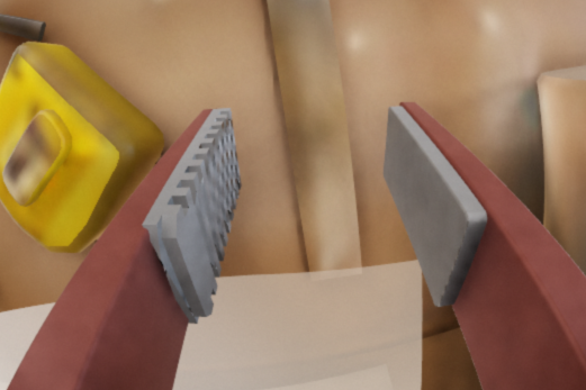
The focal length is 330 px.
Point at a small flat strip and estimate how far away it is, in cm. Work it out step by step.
Location: (328, 129)
Edge pixels: (285, 120), (345, 111)
Size in pixels = sqrt((345 - 285)**2 + (120 - 111)**2) = 61 px
Actual size ~ 1.8 cm
Depth = focal length * actual size / size in pixels = 330 * 1.8 / 61 = 9.7 cm
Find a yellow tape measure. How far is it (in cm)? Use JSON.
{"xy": [56, 155], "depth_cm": 7.4}
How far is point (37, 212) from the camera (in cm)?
8.3
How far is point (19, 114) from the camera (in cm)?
7.5
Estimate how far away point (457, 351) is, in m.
0.123
